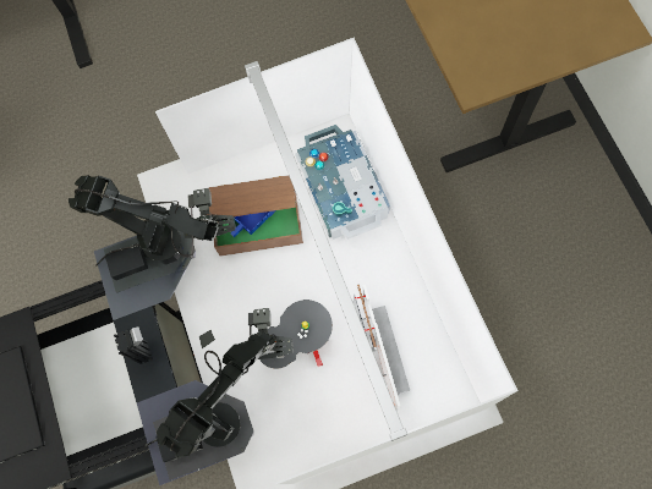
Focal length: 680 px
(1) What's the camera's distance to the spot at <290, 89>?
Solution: roughly 7 ft
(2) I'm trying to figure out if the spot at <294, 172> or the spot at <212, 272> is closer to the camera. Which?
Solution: the spot at <294, 172>
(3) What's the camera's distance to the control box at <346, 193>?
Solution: roughly 7 ft
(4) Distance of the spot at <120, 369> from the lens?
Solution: roughly 7 ft
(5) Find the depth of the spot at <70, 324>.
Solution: roughly 8 ft
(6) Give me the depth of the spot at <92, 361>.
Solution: roughly 7 ft
